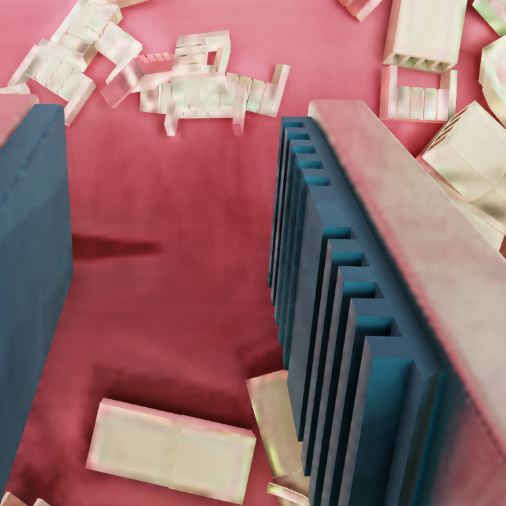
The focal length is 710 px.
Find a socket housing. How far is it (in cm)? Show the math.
Position in the image: (199, 447)
Edges: (92, 432), (250, 468)
Span in pixels = √((250 - 92)² + (468 - 432)²) = 162 px
True span ≈ 2.4 cm
Depth = focal length × true span / span in pixels = 710 × 2.4 / 162 = 10.5 cm
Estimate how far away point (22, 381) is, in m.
0.06
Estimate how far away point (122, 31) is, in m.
0.11
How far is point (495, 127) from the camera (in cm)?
10.4
